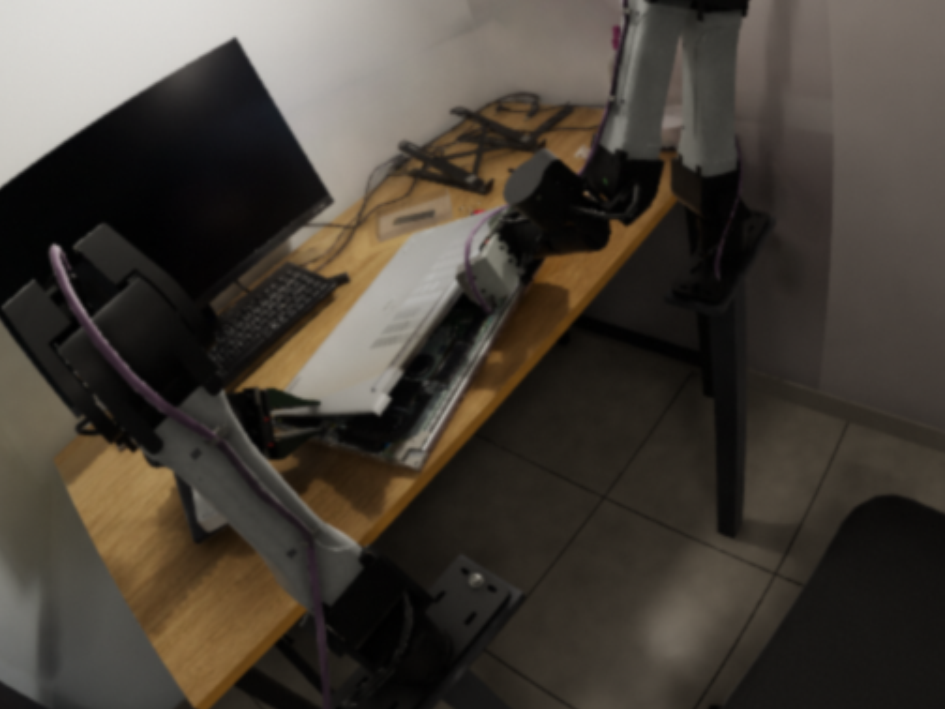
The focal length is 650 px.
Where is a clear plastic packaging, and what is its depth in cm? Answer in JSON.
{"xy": [443, 203], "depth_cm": 115.9}
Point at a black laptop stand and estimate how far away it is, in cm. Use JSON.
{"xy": [454, 173], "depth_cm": 117.1}
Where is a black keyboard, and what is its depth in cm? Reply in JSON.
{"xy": [274, 321], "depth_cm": 96.8}
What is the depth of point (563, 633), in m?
1.209
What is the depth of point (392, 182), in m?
1.291
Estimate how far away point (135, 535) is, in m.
0.724
